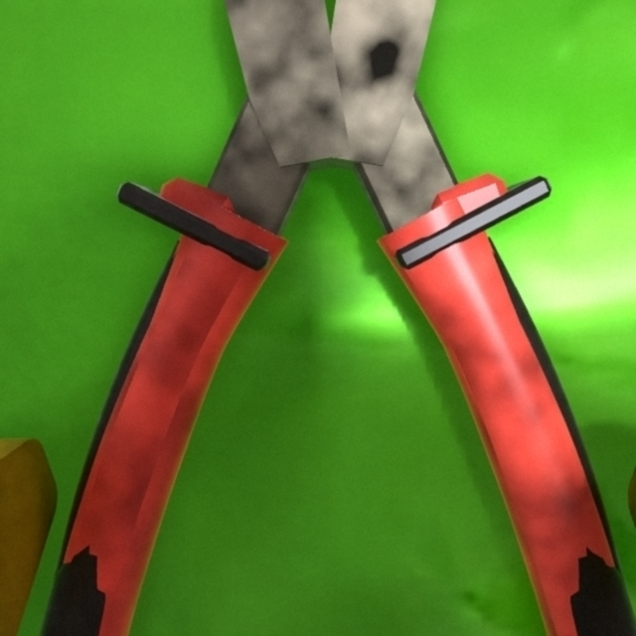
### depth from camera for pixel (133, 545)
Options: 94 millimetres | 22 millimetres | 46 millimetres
94 millimetres

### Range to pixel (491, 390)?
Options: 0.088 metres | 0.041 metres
0.088 metres

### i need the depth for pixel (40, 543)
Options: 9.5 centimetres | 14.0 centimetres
9.5 centimetres

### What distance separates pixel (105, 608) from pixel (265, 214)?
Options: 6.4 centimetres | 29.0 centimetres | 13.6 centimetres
6.4 centimetres

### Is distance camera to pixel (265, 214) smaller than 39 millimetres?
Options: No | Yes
No

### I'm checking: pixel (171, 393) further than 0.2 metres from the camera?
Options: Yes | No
No

